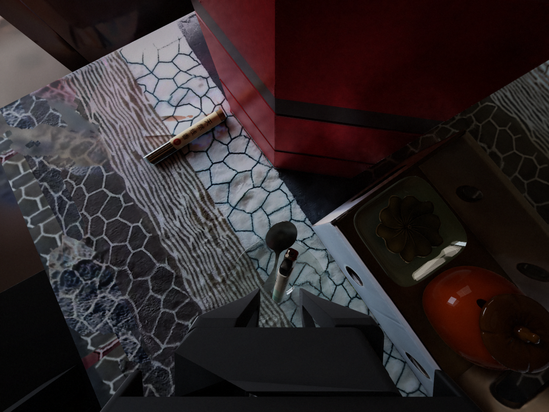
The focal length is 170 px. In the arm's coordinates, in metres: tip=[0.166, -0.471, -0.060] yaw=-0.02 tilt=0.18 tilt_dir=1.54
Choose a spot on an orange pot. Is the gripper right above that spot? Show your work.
Orange pot: pixel (450, 307)
Going straight down, the gripper lands at: (278, 285)
Gap right in the image ≈ 0.174 m
Gap up in the image ≈ -0.025 m
Image right, in the arm's axes = (cos(yaw), sin(yaw)) = (cos(-0.02), sin(-0.02)) = (1.000, -0.020)
Image up, in the arm's axes = (-sin(yaw), cos(yaw)) = (0.020, 1.000)
Move = gap right · image right + gap up · image up = 0.174 · (1.000, -0.020) + (-0.025) · (0.020, 1.000) = (0.173, -0.028) m
New position = tip + move = (0.166, -0.471) + (0.173, -0.028) = (0.339, -0.499) m
Length of the move = √(0.173² + (-0.028)²) = 0.175 m
Lined up (within 0.02 m)? 0.175 ≥ 0.02, so no
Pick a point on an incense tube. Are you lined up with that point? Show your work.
Incense tube: pixel (179, 140)
Going straight down, the gripper lands at: (278, 285)
Gap right in the image ≈ -0.129 m
Gap up in the image ≈ 0.172 m
Image right, in the arm's axes = (cos(yaw), sin(yaw)) = (cos(-0.02), sin(-0.02)) = (1.000, -0.020)
Image up, in the arm's axes = (-sin(yaw), cos(yaw)) = (0.020, 1.000)
Move = gap right · image right + gap up · image up = -0.129 · (1.000, -0.020) + 0.172 · (0.020, 1.000) = (-0.126, 0.175) m
New position = tip + move = (0.166, -0.471) + (-0.126, 0.175) = (0.040, -0.296) m
Length of the move = √((-0.126)² + 0.175²) = 0.216 m
Lined up (within 0.02 m)? 0.216 ≥ 0.02, so no
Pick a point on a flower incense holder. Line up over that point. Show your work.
Flower incense holder: pixel (419, 231)
Going straight down, the gripper lands at: (278, 285)
Gap right in the image ≈ 0.179 m
Gap up in the image ≈ 0.051 m
Image right, in the arm's axes = (cos(yaw), sin(yaw)) = (cos(-0.02), sin(-0.02)) = (1.000, -0.020)
Image up, in the arm's axes = (-sin(yaw), cos(yaw)) = (0.020, 1.000)
Move = gap right · image right + gap up · image up = 0.179 · (1.000, -0.020) + 0.051 · (0.020, 1.000) = (0.180, 0.047) m
New position = tip + move = (0.166, -0.471) + (0.180, 0.047) = (0.346, -0.424) m
Length of the move = √(0.180² + 0.047²) = 0.186 m
Lined up before moving (within 0.02 m)? 0.186 ≥ 0.02, so no
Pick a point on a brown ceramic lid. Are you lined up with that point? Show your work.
Brown ceramic lid: pixel (526, 324)
Going straight down, the gripper lands at: (278, 285)
Gap right in the image ≈ 0.223 m
Gap up in the image ≈ -0.031 m
Image right, in the arm's axes = (cos(yaw), sin(yaw)) = (cos(-0.02), sin(-0.02)) = (1.000, -0.020)
Image up, in the arm's axes = (-sin(yaw), cos(yaw)) = (0.020, 1.000)
Move = gap right · image right + gap up · image up = 0.223 · (1.000, -0.020) + (-0.031) · (0.020, 1.000) = (0.222, -0.035) m
New position = tip + move = (0.166, -0.471) + (0.222, -0.035) = (0.388, -0.506) m
Length of the move = √(0.222² + (-0.035)²) = 0.225 m
Lined up (within 0.02 m)? 0.225 ≥ 0.02, so no
